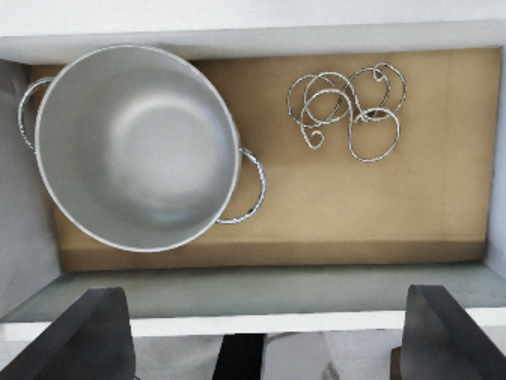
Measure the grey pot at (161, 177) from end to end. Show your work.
Physical size ≈ 12.3 cm
Edges: (54, 199), (224, 102)
Size in pixels = √((224 - 54)² + (199 - 102)²) = 196 px
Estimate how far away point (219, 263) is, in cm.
29.6
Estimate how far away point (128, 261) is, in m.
0.295
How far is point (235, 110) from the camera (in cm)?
26.9
